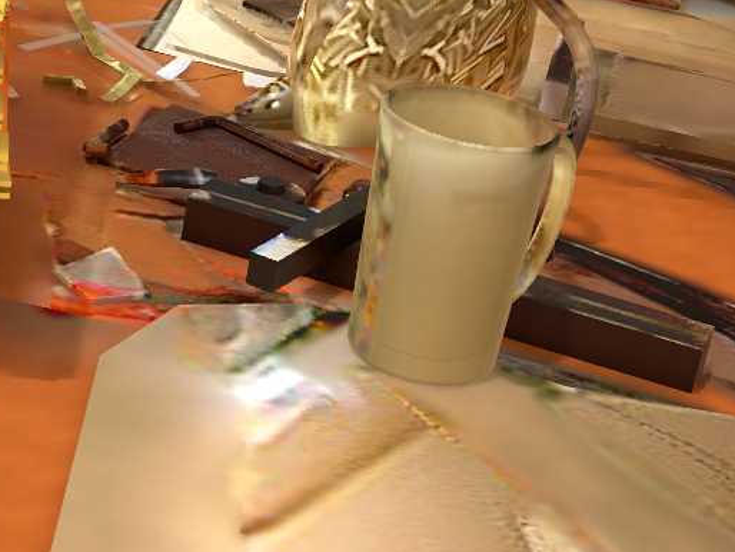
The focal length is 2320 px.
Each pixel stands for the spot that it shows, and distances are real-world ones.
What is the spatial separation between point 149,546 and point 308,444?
0.104 m

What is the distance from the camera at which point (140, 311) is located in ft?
3.048

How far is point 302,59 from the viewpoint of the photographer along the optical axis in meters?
1.138

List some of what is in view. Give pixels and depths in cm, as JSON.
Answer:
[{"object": "dark rectangular bar", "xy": [551, 318], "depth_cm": 96.1}, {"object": "beige mug", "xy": [452, 243], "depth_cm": 87.8}, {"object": "dark hex key", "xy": [268, 146], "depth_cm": 110.8}]

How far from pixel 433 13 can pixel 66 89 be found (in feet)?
0.612

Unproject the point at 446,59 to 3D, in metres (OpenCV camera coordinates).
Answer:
(0.039, -0.106, 1.139)

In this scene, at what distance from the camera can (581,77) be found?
1020 millimetres

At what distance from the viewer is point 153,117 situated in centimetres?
112.5

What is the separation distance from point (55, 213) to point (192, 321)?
4.55 inches

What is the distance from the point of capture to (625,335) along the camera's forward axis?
3.129 ft

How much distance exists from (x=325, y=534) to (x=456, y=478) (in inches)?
2.89

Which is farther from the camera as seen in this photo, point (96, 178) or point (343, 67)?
point (343, 67)

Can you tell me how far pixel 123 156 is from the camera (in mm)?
1071

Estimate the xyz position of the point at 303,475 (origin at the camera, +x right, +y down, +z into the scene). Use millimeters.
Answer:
(-22, 70, 819)

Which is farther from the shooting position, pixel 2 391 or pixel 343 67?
pixel 343 67

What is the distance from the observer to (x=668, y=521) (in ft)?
2.752

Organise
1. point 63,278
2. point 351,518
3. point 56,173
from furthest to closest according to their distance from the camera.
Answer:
point 56,173 > point 63,278 > point 351,518

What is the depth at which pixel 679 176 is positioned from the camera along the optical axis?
1200 millimetres
